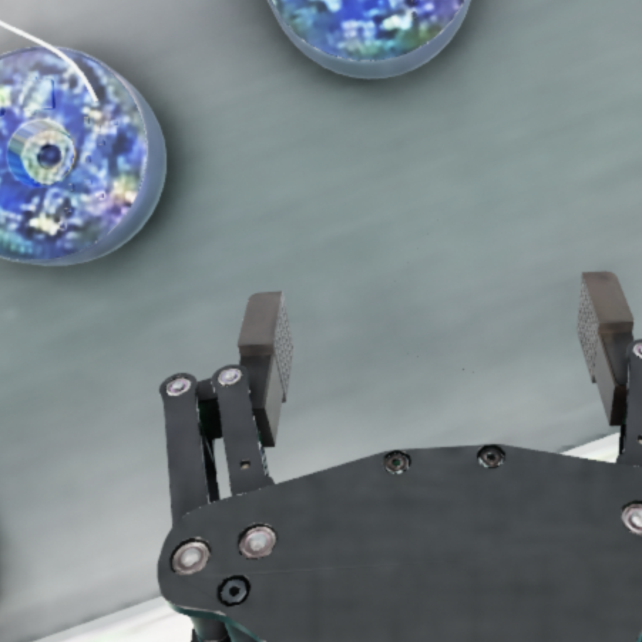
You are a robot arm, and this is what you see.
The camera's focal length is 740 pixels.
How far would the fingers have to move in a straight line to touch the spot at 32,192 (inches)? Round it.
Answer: approx. 5 inches
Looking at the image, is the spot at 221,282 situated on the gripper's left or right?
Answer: left
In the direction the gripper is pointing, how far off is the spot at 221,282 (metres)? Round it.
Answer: approx. 0.05 metres
